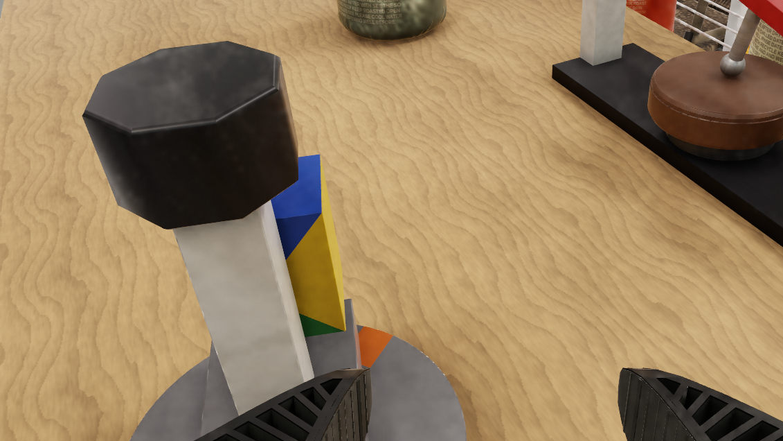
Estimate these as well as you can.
The gripper's remaining advance to be level with point (x=63, y=314) is 5.1 in.
In the pointing direction, the distance still to close between the jaws and the puck at (x=713, y=102) is 7.3 in.
The lateral offset of the puck at (x=713, y=102) from the gripper fingertips is 3.9 in right.
For alignment with point (x=498, y=262), the direction of travel is right.
Aligning the TCP with point (x=230, y=37) requires a shift to the left.
